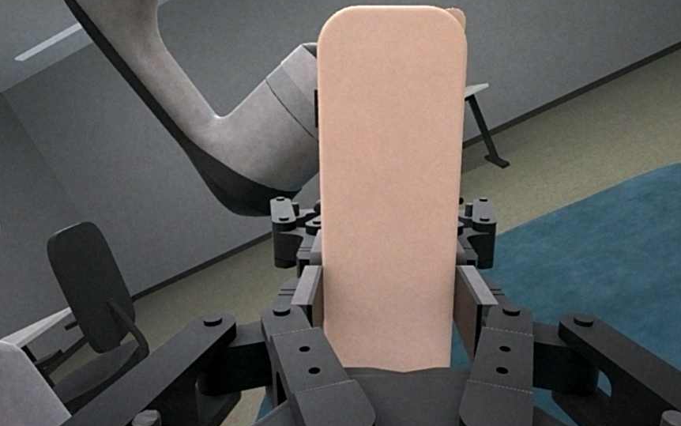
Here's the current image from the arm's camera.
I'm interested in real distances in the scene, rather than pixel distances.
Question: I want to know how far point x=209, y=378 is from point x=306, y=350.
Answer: 3.7 centimetres

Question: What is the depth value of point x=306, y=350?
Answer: 10.4 centimetres

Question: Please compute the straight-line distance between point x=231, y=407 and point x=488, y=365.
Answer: 7.3 centimetres

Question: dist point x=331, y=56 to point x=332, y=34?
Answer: 0.7 centimetres

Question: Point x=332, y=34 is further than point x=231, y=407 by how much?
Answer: 2.4 centimetres

